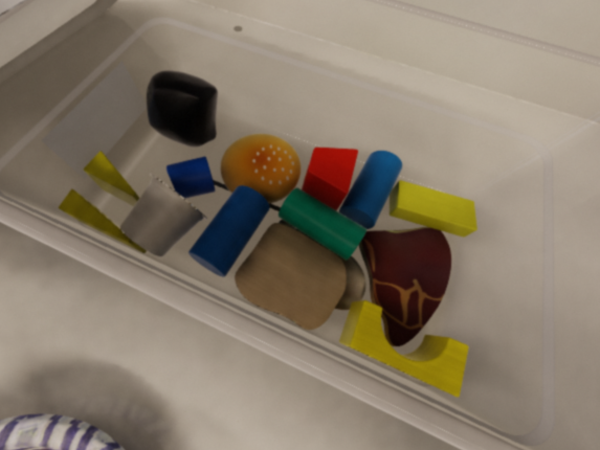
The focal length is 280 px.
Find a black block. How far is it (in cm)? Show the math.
Location: (175, 97)
Edge pixels: (180, 144), (182, 72)
Apparent span = √((182 − 180)² + (144 − 72)²) = 72 px
Physical span ≈ 5.5 cm
Distance = focal length × physical span / apparent span = 280 × 5.5 / 72 = 21.4 cm
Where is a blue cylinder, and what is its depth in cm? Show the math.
Location: (359, 203)
Edge pixels: (356, 179), (389, 195)
Apparent span = √((389 − 356)² + (195 − 179)²) = 37 px
Physical span ≈ 2.8 cm
Distance = focal length × physical span / apparent span = 280 × 2.8 / 37 = 21.2 cm
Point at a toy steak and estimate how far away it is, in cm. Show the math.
Location: (413, 289)
Edge pixels: (400, 230), (422, 328)
Apparent span = √((422 − 400)² + (328 − 230)²) = 100 px
Physical span ≈ 7.1 cm
Distance = focal length × physical span / apparent span = 280 × 7.1 / 100 = 19.9 cm
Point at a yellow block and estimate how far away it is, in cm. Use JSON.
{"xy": [439, 368], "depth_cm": 15.8}
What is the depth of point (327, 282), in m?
0.20
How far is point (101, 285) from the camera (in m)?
0.20
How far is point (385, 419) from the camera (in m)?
0.18
